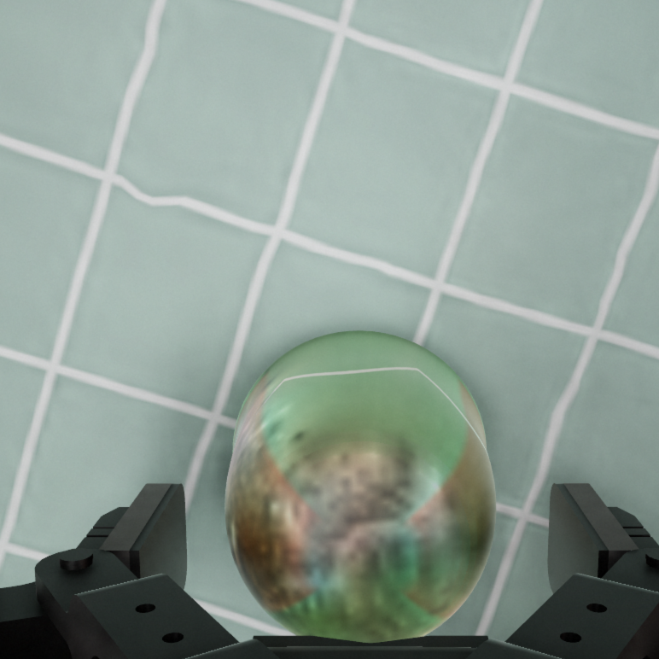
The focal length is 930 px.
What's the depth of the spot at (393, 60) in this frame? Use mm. roughly 206 mm
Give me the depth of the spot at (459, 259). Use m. roughly 0.211 m
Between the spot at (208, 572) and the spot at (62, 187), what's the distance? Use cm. roughly 9.8 cm
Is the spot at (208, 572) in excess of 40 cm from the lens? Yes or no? no
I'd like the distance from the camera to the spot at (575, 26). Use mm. roughly 204 mm
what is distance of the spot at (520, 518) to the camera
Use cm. roughly 22.2 cm
